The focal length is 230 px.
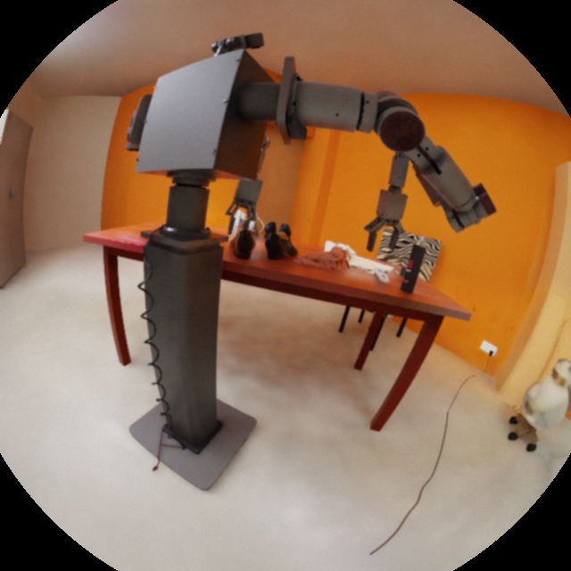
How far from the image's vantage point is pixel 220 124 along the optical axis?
330 millimetres

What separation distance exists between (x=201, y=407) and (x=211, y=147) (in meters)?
0.74

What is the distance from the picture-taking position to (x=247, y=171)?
1.502ft

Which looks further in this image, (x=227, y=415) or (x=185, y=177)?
(x=227, y=415)

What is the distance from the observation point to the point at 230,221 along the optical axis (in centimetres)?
73.8

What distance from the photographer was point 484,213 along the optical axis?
1.258ft

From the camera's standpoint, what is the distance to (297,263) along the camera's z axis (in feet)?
2.63

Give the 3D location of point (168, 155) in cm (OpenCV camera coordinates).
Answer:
(-25.1, -27.8, 38.8)

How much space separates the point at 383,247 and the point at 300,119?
1.95 m

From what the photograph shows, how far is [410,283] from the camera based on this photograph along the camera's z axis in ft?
2.32

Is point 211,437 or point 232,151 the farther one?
point 211,437

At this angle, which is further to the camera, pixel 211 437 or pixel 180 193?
pixel 211 437

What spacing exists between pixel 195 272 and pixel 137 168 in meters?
0.32

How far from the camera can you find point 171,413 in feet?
2.13

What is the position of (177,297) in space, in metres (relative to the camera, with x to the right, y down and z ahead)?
(-0.242, 0.027, 0.469)

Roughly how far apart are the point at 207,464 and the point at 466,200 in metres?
1.13

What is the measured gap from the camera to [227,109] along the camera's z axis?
1.055 feet
